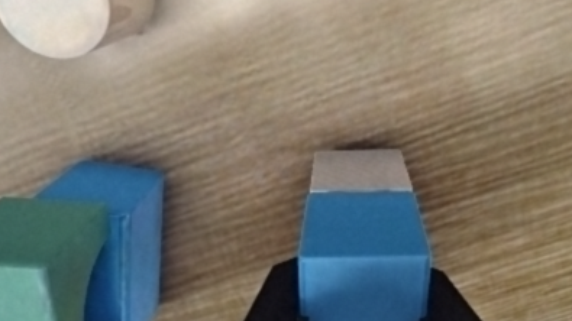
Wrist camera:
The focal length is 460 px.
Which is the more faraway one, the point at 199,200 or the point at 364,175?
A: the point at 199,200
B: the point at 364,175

A: the point at 199,200

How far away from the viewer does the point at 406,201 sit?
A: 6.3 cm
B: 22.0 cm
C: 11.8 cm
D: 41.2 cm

C: 11.8 cm

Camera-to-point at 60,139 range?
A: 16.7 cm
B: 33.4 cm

A: 16.7 cm

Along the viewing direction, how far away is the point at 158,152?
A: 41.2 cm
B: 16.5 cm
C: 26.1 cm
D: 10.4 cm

B: 16.5 cm

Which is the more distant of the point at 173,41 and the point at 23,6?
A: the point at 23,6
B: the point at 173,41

B: the point at 173,41

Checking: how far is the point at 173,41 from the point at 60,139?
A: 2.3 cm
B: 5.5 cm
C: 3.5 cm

B: 5.5 cm

